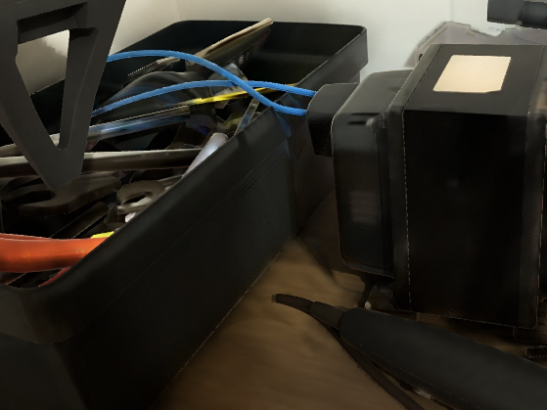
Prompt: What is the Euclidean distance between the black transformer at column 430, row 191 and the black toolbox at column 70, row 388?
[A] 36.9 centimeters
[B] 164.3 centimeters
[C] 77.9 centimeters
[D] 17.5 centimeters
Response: [D] 17.5 centimeters

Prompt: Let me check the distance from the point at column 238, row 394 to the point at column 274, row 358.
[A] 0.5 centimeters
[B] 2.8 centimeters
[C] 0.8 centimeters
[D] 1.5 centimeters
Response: [B] 2.8 centimeters

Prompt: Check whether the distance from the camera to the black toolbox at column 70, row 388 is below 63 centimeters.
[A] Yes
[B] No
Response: [A] Yes

